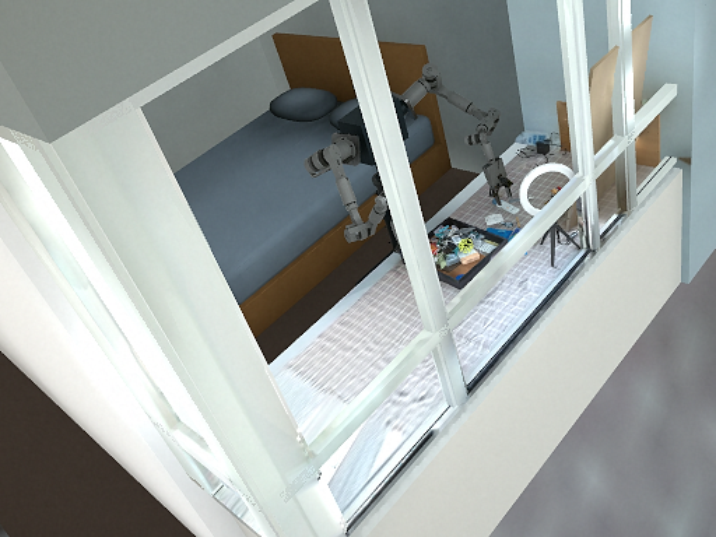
- How far is the tripod at 526,203 from where the picture was taken?
- 2.81 meters
- Compute the depth of point 634,238 in camera coordinates.
- 3.10 meters
- point 276,316 further than 1.9 meters from cam
- yes
- depth check: point 425,491 vs point 260,306, which is farther
- point 260,306
- Point 383,44 is how far from the camera?
- 4.80 meters
- Is the camera more than 7 meters away from point 550,392?
- no
